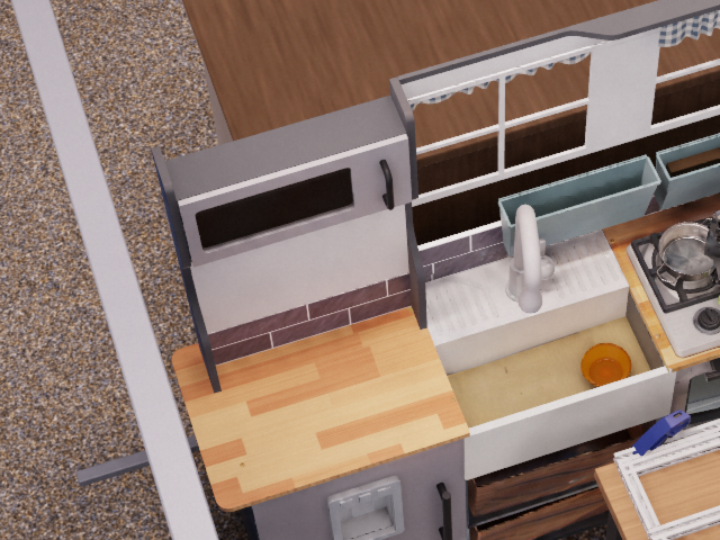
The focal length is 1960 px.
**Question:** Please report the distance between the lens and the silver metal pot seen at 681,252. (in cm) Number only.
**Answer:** 306

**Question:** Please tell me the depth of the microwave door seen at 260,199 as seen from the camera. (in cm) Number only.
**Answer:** 265

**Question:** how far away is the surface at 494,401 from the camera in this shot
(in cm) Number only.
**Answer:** 308

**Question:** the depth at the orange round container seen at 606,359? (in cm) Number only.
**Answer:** 311

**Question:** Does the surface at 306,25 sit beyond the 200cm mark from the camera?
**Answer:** yes

